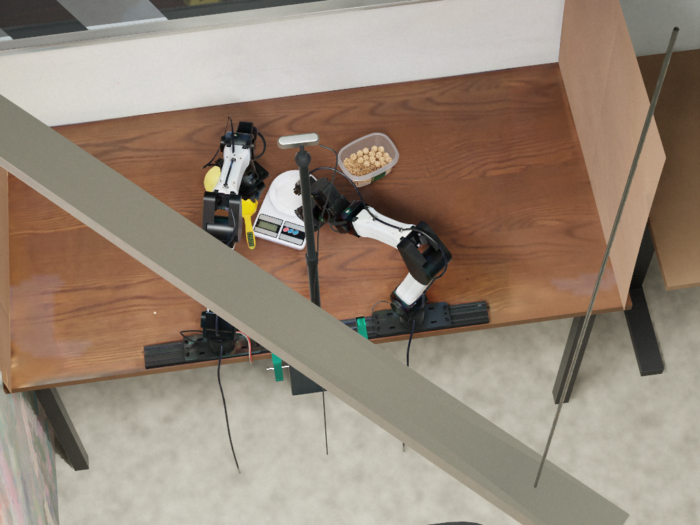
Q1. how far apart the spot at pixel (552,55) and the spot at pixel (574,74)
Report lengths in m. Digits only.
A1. 0.21

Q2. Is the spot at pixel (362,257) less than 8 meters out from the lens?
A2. yes

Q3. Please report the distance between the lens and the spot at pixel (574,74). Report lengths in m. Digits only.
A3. 4.02

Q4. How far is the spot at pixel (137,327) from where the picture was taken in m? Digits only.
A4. 3.85

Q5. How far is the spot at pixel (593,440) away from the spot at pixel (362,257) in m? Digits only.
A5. 1.05

